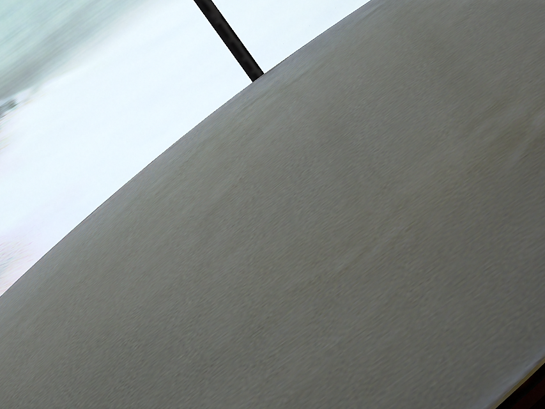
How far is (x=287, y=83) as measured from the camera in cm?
86.8

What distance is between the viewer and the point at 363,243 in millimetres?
666

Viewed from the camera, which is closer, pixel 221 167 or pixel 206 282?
pixel 206 282

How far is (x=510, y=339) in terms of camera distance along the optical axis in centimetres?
56.5

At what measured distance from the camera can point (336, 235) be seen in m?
0.69

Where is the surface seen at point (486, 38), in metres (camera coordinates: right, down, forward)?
(0.061, -0.048, 0.746)

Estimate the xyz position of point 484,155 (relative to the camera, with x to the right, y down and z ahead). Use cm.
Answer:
(5.4, -1.2, 66.2)

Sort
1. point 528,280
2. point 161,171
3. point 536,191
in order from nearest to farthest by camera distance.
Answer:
point 528,280
point 536,191
point 161,171

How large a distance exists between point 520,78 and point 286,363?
11.3 cm

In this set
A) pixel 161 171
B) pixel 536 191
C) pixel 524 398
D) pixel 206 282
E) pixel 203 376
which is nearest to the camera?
pixel 524 398

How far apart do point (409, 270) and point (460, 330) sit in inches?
1.91

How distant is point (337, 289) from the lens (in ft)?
2.14

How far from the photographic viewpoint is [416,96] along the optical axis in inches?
29.22

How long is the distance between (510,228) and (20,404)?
0.655 feet

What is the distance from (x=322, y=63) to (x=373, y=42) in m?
0.03

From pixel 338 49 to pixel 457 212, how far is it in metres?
0.23

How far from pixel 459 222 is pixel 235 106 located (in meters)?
0.27

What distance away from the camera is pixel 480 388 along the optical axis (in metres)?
0.56

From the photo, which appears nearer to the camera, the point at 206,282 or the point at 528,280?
the point at 528,280

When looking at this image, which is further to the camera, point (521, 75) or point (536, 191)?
point (521, 75)

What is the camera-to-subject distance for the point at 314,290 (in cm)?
66.1

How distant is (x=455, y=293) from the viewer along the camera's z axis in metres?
0.60

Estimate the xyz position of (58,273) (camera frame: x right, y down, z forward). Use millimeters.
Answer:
(-71, 23, 864)
